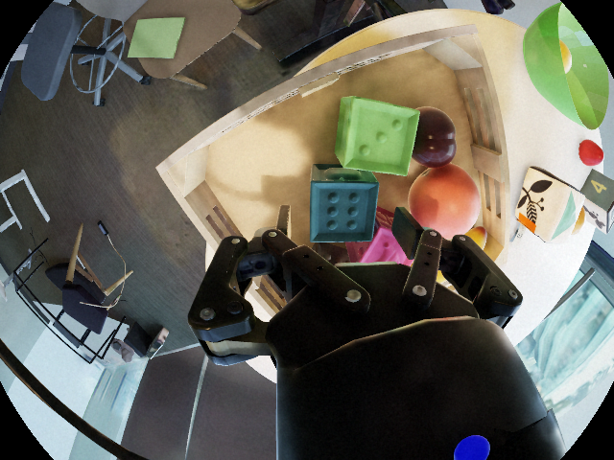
What depth does the camera see the low chair near (78, 296) at?
1. 81.7 inches
2. 21.8 inches
3. 42.2 inches
4. 11.2 inches
-> 3
Give the depth of the white cube near (546, 196) relative to the camera.
1. 14.2 inches
2. 1.8 inches
3. 3.6 inches
4. 7.1 inches
-> 4
Calculate the distance from the green block near (366, 144) to the white cube near (546, 196).
1. 2.6 inches
2. 9.9 inches
3. 5.0 inches
-> 2
Figure out the depth difference between the swivel chair near (129, 71) and the closer green block near (366, 144)
1. 39.8 inches
2. 26.2 inches
-> 2
